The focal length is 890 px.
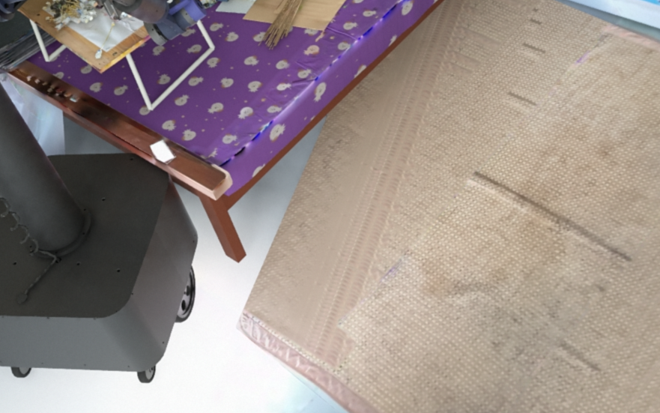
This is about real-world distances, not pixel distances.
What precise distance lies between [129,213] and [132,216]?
0.015 metres

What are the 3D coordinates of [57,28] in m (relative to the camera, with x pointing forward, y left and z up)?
(2.533, 0.776, 0.505)

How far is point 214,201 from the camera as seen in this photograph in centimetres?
261.9

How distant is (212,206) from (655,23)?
5.605 feet

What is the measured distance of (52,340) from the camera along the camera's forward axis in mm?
2437

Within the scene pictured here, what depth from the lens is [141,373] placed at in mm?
2557

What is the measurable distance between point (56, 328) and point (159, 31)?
0.840m

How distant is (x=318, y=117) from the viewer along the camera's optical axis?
2.841 meters

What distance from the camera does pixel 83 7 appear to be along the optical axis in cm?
254.9

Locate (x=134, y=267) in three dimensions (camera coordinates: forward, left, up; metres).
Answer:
(2.389, 0.524, -0.163)

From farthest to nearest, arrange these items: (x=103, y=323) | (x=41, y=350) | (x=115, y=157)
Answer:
1. (x=115, y=157)
2. (x=41, y=350)
3. (x=103, y=323)

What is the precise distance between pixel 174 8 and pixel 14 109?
46.8 centimetres

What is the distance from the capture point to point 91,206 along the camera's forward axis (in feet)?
8.419

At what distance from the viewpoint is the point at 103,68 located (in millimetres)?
2396

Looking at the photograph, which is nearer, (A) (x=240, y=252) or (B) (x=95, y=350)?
(B) (x=95, y=350)

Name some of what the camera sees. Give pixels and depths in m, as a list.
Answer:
- white paper (238, 3): 2.967 m
- brown cardboard sheets (323, 0): 2.891 m
- twig broom (286, 14): 2.865 m

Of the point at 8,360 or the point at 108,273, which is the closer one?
the point at 108,273

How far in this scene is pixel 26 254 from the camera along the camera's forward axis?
2.494m
